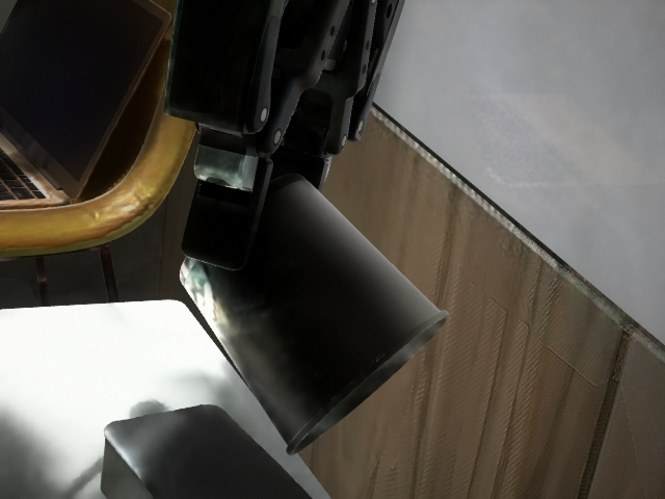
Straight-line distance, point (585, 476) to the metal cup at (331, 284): 518 millimetres.
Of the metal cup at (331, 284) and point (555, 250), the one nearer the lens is the metal cup at (331, 284).
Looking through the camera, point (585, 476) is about 876 millimetres away.
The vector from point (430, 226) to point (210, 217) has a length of 660 millimetres.
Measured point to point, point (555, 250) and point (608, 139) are 97 millimetres apart.
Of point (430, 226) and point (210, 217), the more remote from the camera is point (430, 226).
